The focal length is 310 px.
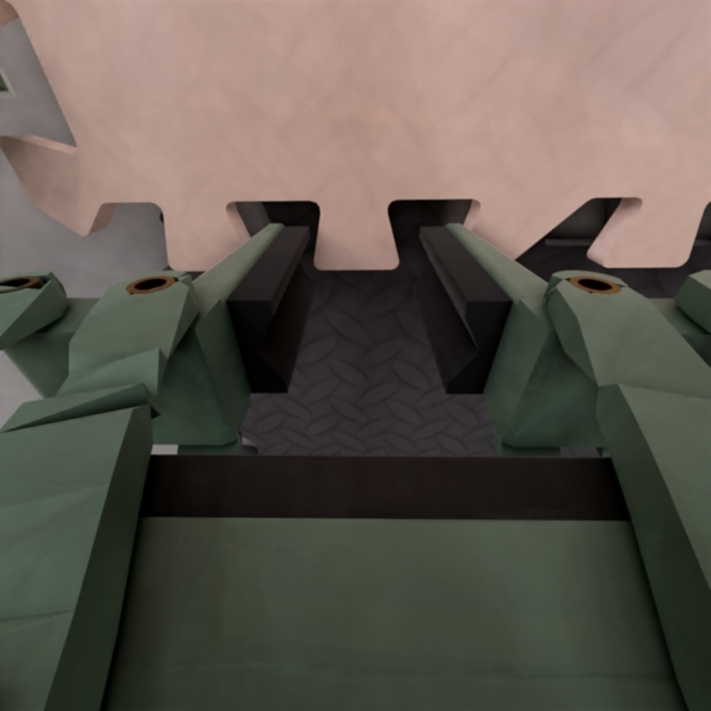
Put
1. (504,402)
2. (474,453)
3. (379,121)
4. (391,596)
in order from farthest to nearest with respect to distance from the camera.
(474,453) → (379,121) → (504,402) → (391,596)

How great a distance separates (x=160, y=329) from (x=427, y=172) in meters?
0.079

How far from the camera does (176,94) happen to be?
0.243ft

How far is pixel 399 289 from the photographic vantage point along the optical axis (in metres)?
0.142

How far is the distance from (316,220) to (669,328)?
11.8cm

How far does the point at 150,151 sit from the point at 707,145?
0.146m

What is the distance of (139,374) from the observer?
0.029m

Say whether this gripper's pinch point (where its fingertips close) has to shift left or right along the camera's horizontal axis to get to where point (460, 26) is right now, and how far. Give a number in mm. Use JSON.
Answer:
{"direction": "right", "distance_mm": 20}

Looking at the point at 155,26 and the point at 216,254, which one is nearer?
the point at 155,26

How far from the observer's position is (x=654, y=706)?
0.56 inches

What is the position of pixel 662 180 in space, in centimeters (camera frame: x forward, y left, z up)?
(8.4, -8.5, 4.8)

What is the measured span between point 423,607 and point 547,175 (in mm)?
104

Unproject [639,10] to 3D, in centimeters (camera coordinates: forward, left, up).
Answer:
(6.6, -6.1, 7.4)

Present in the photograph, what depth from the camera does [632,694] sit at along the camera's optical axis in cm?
1.5

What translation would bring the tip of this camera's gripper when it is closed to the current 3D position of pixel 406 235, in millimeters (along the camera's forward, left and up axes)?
(31, -18, 20)

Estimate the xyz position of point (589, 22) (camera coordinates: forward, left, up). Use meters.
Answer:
(0.067, -0.051, 0.073)

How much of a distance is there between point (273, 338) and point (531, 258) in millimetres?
120

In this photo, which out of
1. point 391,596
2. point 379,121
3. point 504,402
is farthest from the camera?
point 379,121

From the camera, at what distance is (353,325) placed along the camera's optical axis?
0.155 m

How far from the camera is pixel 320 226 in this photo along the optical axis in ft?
0.301

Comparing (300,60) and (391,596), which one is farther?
(300,60)

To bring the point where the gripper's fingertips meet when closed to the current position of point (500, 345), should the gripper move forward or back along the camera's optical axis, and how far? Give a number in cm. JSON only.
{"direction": "back", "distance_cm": 4.1}

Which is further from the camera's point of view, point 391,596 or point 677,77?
point 677,77

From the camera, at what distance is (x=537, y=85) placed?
73 mm

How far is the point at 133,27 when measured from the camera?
0.221 ft

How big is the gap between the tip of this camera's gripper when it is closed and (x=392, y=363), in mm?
82

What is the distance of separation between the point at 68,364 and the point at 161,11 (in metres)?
0.079
